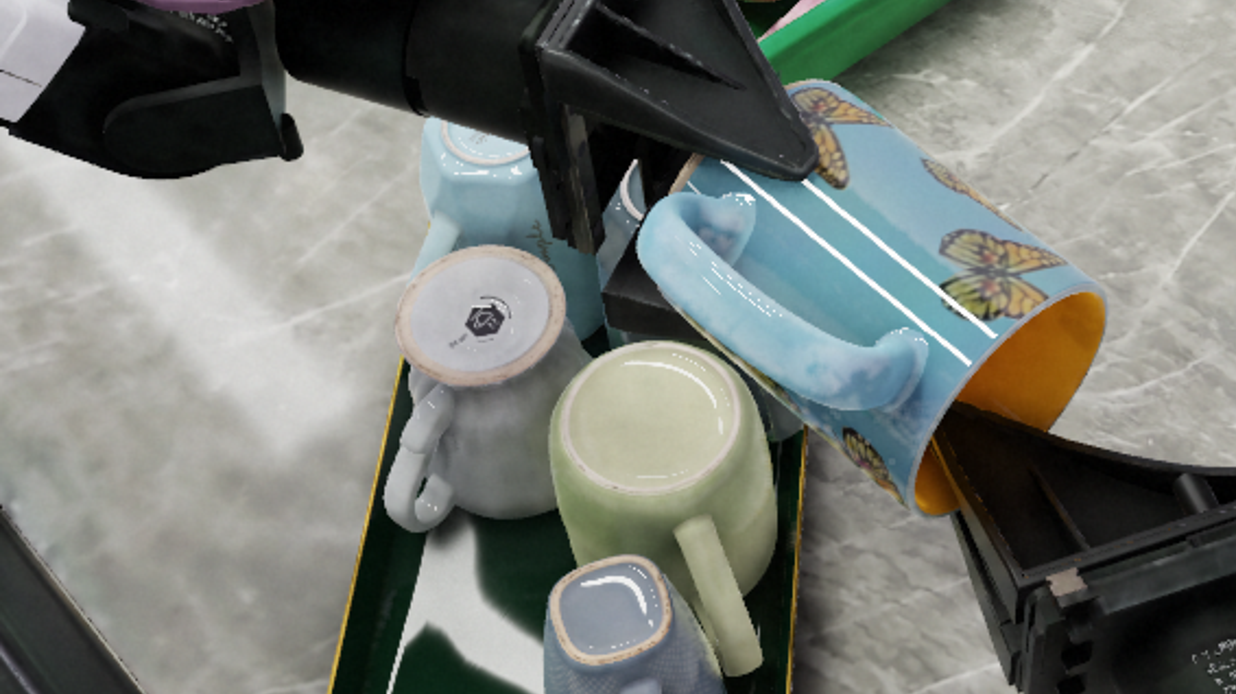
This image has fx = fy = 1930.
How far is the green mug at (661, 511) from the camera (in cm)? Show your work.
Real span ≈ 8.5 cm
Edges: (563, 524), (774, 498)
Apparent span = √((774 − 563)² + (524 − 498)²) = 213 px
Distance from the camera = focal length × real span / apparent span = 1930 × 8.5 / 213 = 77.0 cm
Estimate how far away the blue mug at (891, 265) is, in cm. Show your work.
Real span ≈ 8.3 cm
Edges: (779, 401), (963, 181)
Apparent span = √((963 − 779)² + (401 − 181)²) = 287 px
Distance from the camera = focal length × real span / apparent span = 1930 × 8.3 / 287 = 55.8 cm
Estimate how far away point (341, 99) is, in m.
0.978
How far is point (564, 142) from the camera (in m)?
0.592
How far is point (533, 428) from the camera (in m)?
0.788
